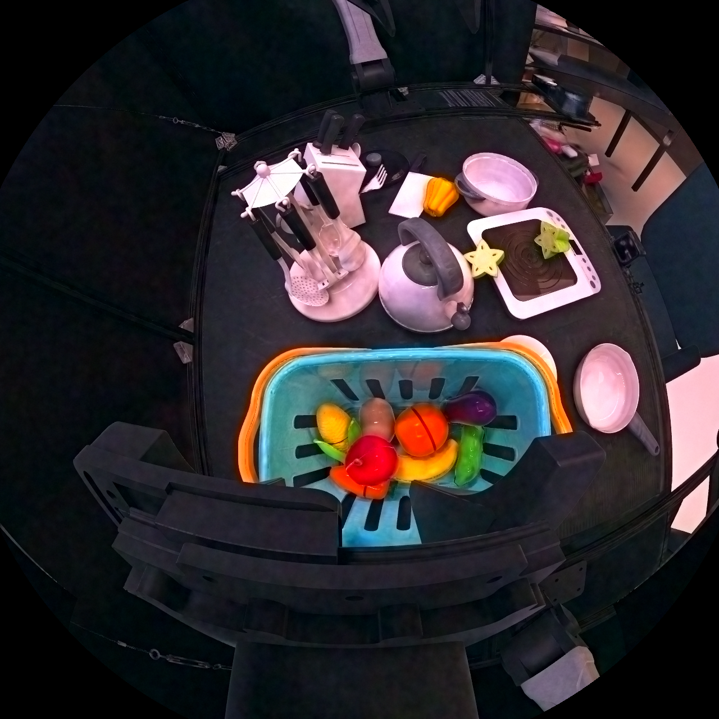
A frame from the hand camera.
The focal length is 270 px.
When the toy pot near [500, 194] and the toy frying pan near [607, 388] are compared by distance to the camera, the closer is the toy frying pan.
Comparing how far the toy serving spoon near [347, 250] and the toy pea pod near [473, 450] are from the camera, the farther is the toy serving spoon.
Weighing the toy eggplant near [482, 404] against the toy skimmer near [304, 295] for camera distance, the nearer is the toy eggplant.
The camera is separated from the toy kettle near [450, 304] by 28 cm.
